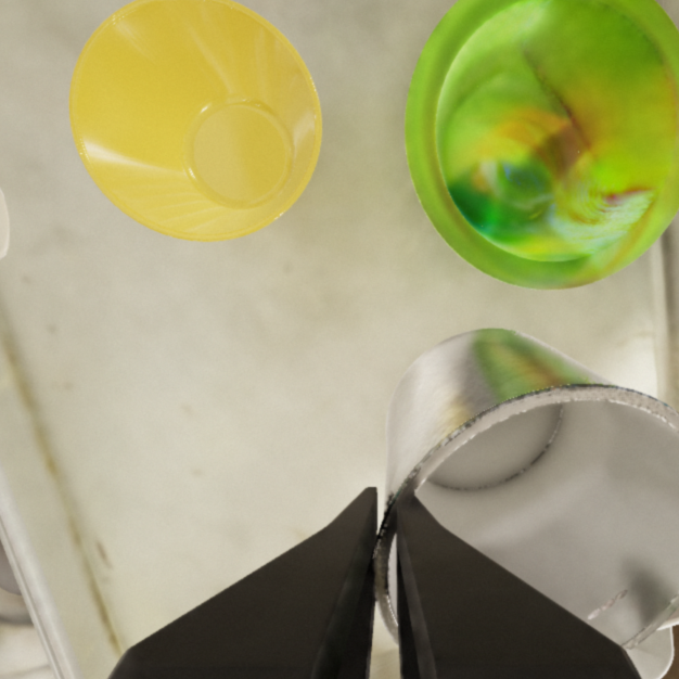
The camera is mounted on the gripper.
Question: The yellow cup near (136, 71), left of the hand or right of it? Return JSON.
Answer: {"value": "left"}

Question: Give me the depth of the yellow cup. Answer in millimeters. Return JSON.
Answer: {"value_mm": 173}

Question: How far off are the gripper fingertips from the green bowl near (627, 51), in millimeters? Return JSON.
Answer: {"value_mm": 223}

